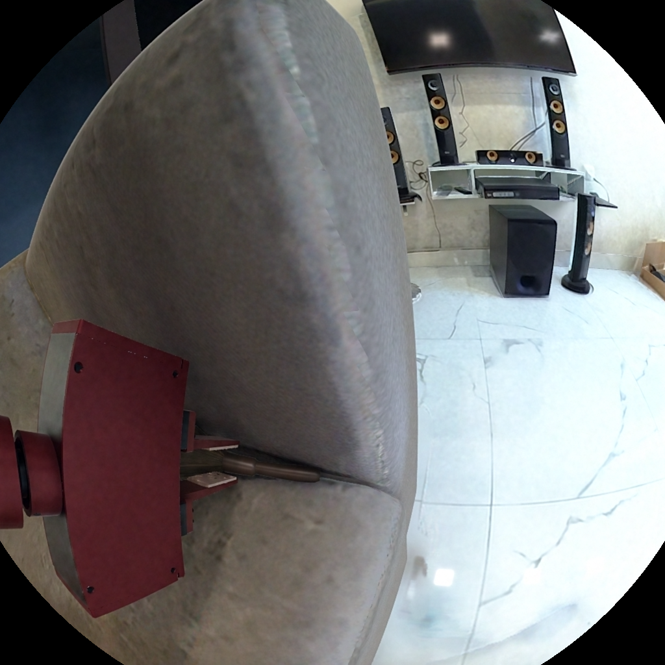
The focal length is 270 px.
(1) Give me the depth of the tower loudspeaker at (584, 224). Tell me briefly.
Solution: Close to 76.8 centimeters.
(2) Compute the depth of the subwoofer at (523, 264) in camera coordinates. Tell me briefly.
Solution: I'd estimate 93.3 centimeters.
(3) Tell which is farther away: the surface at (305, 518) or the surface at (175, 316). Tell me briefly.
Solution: The surface at (305, 518), by depth.
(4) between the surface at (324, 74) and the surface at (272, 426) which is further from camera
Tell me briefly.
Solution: Looks like the surface at (272, 426).
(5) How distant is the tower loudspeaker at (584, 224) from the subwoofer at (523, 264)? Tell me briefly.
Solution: It's about 40.7 centimeters.
